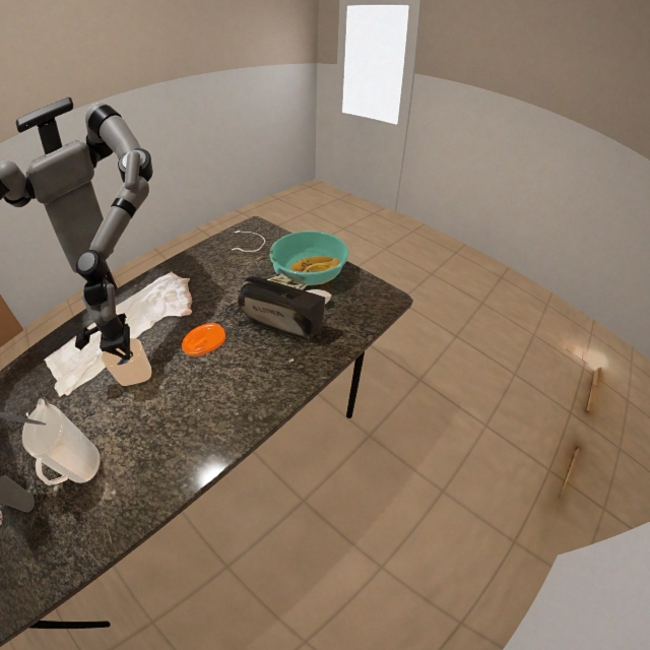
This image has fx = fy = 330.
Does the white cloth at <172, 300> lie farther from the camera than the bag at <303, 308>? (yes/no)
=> Yes
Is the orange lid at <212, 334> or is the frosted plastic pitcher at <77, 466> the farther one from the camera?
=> The orange lid is the farther one.
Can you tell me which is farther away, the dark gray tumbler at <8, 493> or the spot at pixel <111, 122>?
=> The spot at pixel <111, 122> is deeper.
